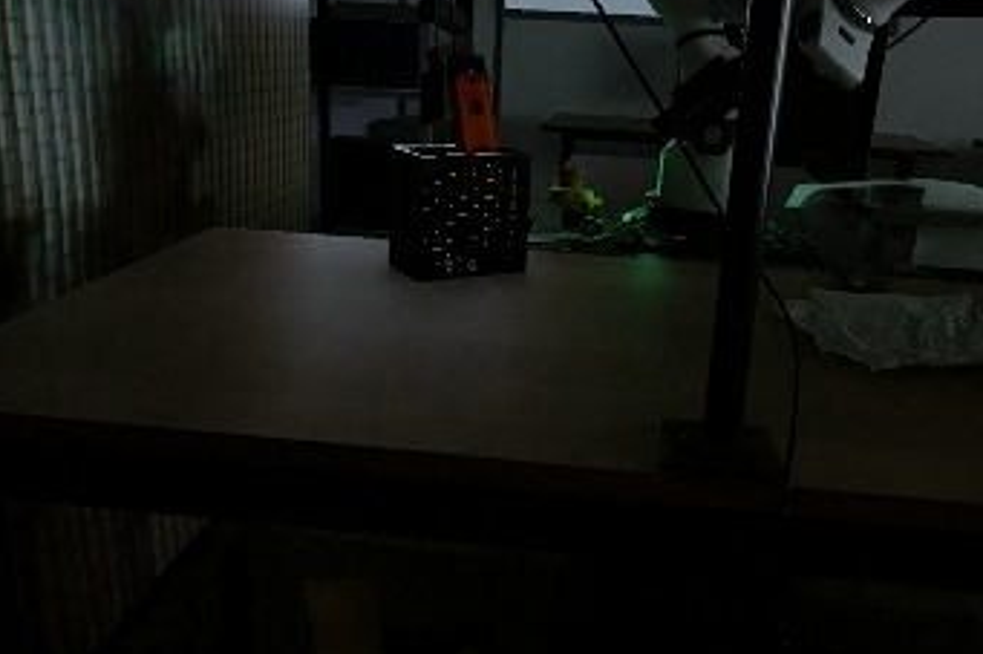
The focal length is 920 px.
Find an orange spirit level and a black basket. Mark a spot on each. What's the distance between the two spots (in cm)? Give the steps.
Orange spirit level: at (459, 73), depth ≈ 103.8 cm
Black basket: at (407, 260), depth ≈ 100.9 cm
Offset across the image ≈ 22.0 cm
Depth offset = 103.8 - 100.9 = 2.9 cm
Total distance = sqrt(offset across the image^2 + depth offset^2) = sqrt(22.0^2 + 2.9^2) = 22.2 cm
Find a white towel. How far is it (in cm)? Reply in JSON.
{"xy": [837, 318], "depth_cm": 91.4}
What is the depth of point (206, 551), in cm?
109.4
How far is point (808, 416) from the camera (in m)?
0.69
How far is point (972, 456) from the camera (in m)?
0.64
